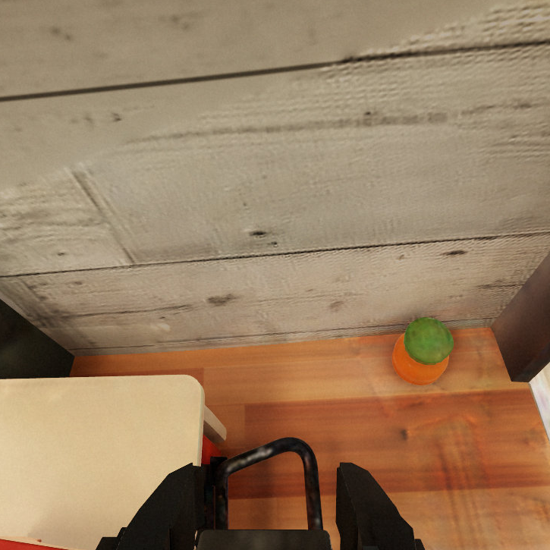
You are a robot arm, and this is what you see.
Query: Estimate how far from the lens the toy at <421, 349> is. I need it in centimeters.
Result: About 28.3 centimeters.
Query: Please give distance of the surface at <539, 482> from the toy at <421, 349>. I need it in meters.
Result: About 0.111 meters.
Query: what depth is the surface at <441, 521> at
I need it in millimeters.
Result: About 273 millimeters.
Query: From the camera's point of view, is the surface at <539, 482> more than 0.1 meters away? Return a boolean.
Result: True
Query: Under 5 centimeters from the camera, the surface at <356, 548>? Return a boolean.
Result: False
